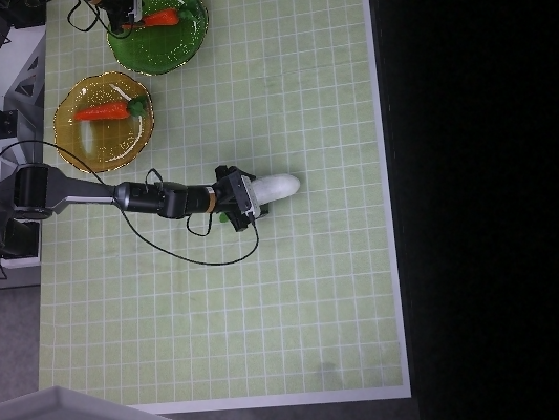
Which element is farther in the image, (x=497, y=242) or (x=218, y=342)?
(x=497, y=242)

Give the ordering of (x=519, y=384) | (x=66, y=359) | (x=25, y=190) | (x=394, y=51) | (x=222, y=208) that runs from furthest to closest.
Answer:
(x=394, y=51)
(x=519, y=384)
(x=66, y=359)
(x=222, y=208)
(x=25, y=190)

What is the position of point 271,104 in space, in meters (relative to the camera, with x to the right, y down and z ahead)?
(-0.019, -0.236, 1.737)

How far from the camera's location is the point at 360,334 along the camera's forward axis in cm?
156.6

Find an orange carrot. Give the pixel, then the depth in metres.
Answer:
(162,17), 1.815 metres

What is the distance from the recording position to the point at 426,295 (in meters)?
2.302

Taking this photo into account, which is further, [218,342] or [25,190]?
[218,342]

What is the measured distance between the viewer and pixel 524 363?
2.199 m

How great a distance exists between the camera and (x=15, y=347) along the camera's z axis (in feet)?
8.270

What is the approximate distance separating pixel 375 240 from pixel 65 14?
0.964 m

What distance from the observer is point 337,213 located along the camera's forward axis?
1.641m

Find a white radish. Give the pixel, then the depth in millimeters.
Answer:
(285, 184), 1631 millimeters

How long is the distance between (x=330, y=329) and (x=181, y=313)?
12.63 inches

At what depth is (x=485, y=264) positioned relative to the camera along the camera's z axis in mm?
2293

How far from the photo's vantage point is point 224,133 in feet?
5.716

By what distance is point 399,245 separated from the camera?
2358 mm

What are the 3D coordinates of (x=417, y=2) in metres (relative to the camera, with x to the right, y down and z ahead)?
(0.454, -0.680, 2.556)

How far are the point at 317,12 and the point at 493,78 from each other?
0.881 meters

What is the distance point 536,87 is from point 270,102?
105.6 centimetres
